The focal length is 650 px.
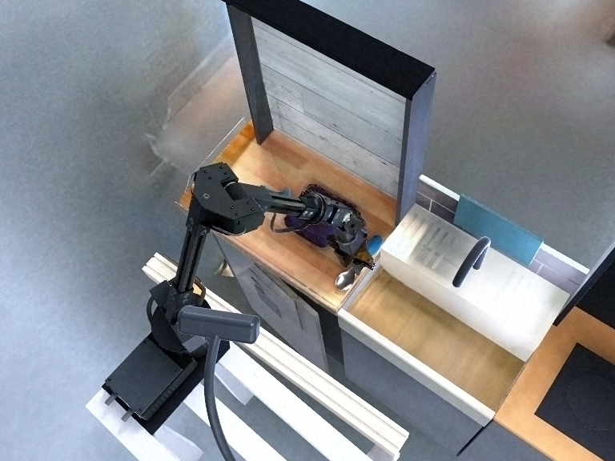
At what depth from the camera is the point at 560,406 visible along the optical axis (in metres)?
1.073

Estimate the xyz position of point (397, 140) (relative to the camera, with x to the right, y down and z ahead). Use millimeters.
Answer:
(151, -151, 1094)

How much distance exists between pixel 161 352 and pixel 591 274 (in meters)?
0.671

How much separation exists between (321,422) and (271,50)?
62.7cm

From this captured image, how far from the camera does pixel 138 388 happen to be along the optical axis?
3.384 feet

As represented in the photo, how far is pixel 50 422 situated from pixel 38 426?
0.104 feet

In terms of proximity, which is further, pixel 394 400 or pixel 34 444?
pixel 34 444

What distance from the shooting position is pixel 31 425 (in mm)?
1684

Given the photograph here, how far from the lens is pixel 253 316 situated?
748mm

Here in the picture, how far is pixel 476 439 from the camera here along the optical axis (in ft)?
4.191

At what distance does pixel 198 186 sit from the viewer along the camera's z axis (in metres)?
0.825

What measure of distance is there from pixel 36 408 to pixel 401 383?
3.253ft

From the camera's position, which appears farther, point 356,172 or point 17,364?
point 17,364

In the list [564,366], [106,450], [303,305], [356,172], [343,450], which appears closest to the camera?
[343,450]

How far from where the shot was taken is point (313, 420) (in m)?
1.034

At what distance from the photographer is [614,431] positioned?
1.049 m

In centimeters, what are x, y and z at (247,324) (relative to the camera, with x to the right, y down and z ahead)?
(-6.8, 10.6, 73.3)
